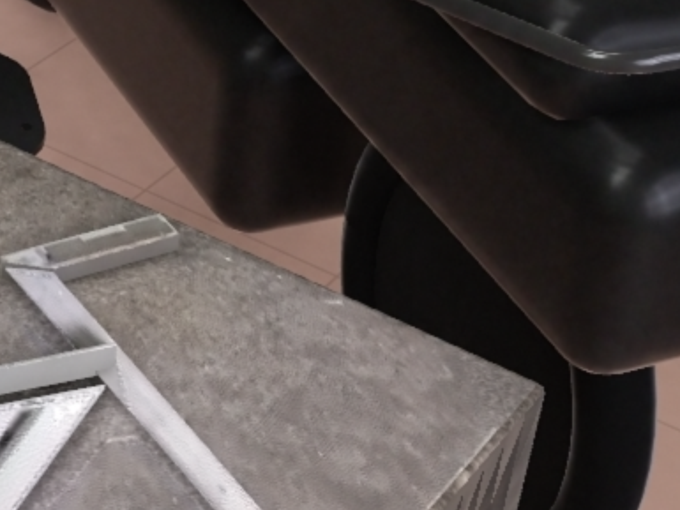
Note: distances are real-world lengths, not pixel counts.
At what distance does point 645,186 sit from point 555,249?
11.8 cm

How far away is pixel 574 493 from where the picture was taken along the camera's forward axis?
2166 mm

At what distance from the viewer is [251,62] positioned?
7.907 feet

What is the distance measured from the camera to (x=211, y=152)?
2.502 metres

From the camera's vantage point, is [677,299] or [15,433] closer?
[15,433]

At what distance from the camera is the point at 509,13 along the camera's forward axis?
1937mm

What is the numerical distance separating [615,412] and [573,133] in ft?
1.017

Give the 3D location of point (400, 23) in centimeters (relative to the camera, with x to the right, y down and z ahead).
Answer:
(5.7, -21.9, 213.7)

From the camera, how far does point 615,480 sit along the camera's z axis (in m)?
2.137

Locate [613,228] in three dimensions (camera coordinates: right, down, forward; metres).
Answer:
(0.230, -0.022, 1.898)

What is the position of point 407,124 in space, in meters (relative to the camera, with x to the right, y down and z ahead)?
(0.064, -0.125, 2.159)

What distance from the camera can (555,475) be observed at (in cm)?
222.8

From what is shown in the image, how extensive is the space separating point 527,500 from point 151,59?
70.4 centimetres

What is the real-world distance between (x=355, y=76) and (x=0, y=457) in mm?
939

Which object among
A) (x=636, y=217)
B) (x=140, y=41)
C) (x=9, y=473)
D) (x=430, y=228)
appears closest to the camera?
(x=9, y=473)

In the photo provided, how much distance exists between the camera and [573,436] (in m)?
2.159

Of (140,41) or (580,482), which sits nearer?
(580,482)

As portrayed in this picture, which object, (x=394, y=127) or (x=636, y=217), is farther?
(x=394, y=127)

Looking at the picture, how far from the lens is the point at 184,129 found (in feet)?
8.385

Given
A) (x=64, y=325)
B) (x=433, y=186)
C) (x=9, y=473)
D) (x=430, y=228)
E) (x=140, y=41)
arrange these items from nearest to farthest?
1. (x=9, y=473)
2. (x=64, y=325)
3. (x=433, y=186)
4. (x=430, y=228)
5. (x=140, y=41)

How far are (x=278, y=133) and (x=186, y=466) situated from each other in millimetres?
1088

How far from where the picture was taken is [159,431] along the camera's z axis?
4.653 feet

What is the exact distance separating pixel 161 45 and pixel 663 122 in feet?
2.624
